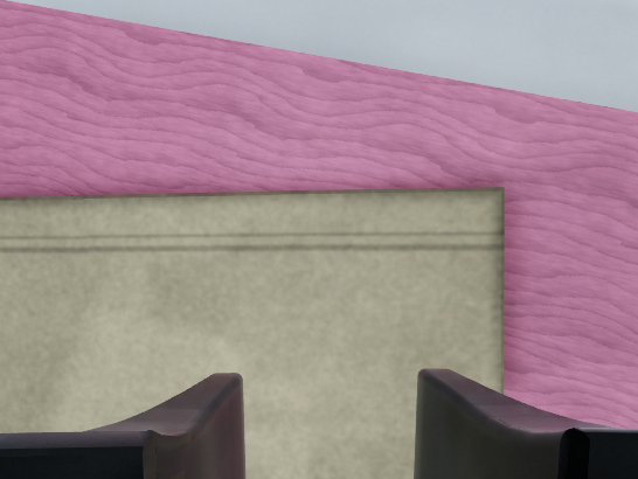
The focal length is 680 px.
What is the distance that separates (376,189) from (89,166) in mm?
103

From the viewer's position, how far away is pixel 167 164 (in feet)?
0.777

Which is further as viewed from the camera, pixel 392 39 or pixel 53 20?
pixel 392 39

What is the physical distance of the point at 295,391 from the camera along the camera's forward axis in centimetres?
23.4

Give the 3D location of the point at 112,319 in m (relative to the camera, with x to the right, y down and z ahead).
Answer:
(-0.074, 0.029, 0.242)

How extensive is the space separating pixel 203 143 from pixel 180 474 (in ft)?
0.560

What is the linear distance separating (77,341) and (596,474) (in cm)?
21.3

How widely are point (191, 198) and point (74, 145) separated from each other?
0.049m

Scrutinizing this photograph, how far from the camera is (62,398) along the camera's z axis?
0.248 m

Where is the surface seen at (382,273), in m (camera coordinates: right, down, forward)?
(0.021, 0.011, 0.225)

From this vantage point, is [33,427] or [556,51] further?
[556,51]

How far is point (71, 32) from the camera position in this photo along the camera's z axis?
237 mm

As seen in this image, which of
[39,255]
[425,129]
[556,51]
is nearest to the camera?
[425,129]

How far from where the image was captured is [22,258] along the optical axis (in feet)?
0.802

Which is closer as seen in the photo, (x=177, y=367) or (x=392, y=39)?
(x=177, y=367)

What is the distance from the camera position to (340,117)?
226mm

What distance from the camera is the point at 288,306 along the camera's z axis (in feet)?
0.759

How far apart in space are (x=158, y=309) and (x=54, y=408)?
0.185ft

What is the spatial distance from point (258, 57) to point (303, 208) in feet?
0.175

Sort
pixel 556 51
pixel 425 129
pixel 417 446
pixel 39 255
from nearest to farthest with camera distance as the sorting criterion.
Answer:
pixel 417 446 < pixel 425 129 < pixel 39 255 < pixel 556 51

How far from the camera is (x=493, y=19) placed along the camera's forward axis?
28.4 cm

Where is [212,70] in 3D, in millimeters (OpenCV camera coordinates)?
(-37, -58, 231)

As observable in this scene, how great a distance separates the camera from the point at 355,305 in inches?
8.96
